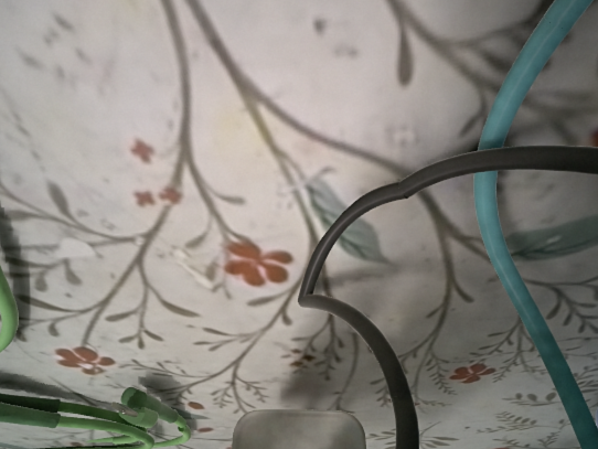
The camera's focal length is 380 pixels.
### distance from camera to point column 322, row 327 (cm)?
~10.7 cm

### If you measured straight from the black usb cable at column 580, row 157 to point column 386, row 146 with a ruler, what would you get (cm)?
~2.6 cm

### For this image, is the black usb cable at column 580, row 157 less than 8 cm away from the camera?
Yes

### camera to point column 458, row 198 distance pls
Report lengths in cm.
~7.2 cm

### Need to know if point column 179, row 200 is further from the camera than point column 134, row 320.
No

